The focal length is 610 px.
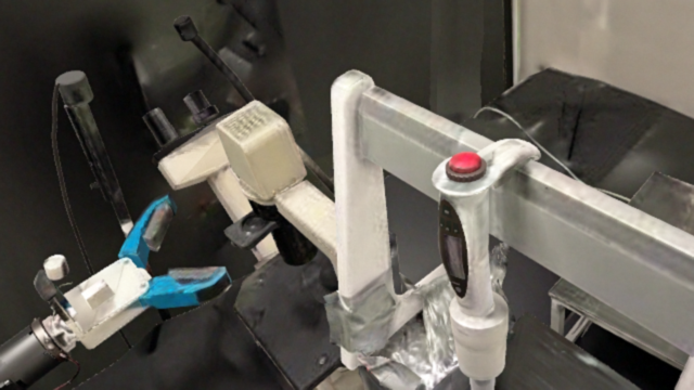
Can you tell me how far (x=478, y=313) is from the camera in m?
0.39

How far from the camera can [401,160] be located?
41.9cm

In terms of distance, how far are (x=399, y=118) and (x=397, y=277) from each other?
0.38 metres

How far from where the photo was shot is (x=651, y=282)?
0.30 metres

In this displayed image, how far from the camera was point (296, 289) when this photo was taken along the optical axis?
76.6cm

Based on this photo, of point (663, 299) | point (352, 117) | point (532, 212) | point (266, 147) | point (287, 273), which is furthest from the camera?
point (287, 273)

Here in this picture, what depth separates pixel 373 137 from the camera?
433 millimetres

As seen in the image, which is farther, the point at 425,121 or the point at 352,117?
the point at 352,117

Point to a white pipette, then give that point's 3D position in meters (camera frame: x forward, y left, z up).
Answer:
(475,338), at (0.390, -0.083, -0.092)

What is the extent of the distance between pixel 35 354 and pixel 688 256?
0.66 meters

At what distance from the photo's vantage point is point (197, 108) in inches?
31.69

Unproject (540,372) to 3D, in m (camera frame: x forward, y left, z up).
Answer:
(0.656, -0.210, -0.192)

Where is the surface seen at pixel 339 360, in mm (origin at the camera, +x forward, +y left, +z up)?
(683, 8, -186)

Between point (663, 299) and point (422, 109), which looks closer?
point (663, 299)

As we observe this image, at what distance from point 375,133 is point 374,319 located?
0.20 meters

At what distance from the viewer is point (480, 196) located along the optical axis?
338 millimetres

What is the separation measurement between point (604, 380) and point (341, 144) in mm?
406

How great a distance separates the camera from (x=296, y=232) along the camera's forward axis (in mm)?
658
